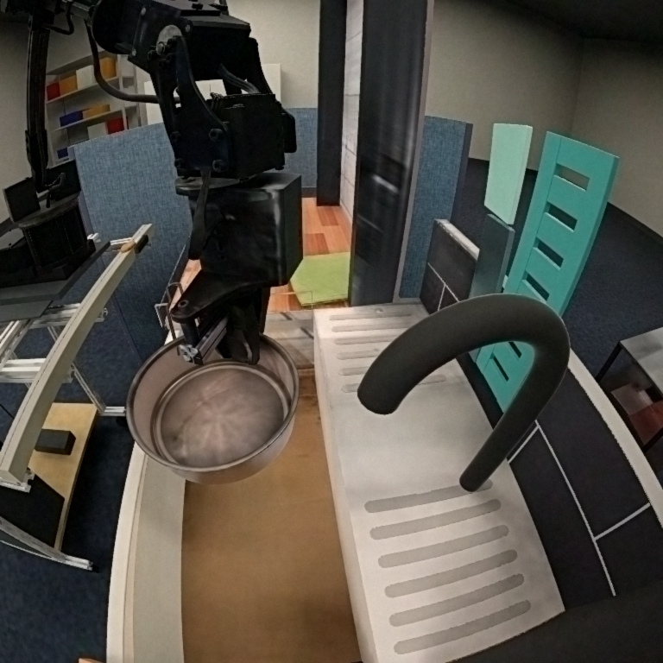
What distance is the round metal container at (214, 405) from the camera at?
(A) 19.1 cm (B) 11.6 cm (C) 31.3 cm
=> A
What's the distance to the point at (511, 438) from the camera position?
(A) 15.2 cm (B) 7.7 cm (C) 30.0 cm
=> A
If I'm looking through this camera, how far away is the point at (382, 51)?
(A) 19.5 cm (B) 31.4 cm
=> A
